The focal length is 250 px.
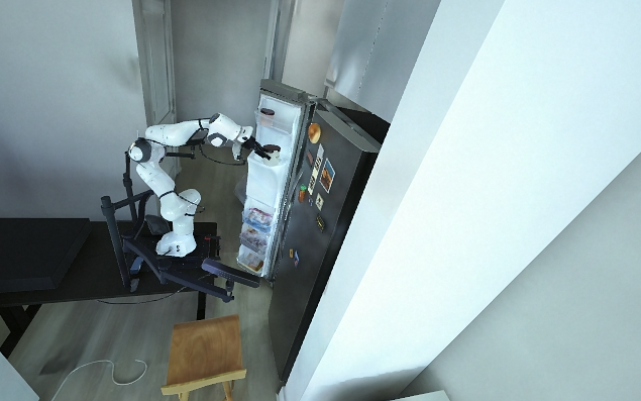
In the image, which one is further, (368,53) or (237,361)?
(237,361)

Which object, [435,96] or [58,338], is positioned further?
[58,338]

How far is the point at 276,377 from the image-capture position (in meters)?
1.752

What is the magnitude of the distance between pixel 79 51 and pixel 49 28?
0.543ft

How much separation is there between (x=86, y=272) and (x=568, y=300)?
2205 mm

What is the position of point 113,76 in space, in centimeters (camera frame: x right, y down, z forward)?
(-154.5, -91.9, 174.7)

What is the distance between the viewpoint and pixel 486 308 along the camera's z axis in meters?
1.205

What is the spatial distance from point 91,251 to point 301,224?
1.270 metres

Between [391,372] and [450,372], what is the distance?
1.007 ft

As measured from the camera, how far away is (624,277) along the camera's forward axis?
32.54 inches

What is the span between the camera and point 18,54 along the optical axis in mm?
1533

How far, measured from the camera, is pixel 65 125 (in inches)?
71.52

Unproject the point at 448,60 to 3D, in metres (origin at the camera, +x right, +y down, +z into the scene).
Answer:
(0.269, -0.297, 0.545)

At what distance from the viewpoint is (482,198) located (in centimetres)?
73.1

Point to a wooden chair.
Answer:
(212,353)

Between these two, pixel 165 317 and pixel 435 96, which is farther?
pixel 165 317

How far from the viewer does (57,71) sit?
1.636 metres

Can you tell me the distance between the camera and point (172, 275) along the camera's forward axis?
30.22 inches
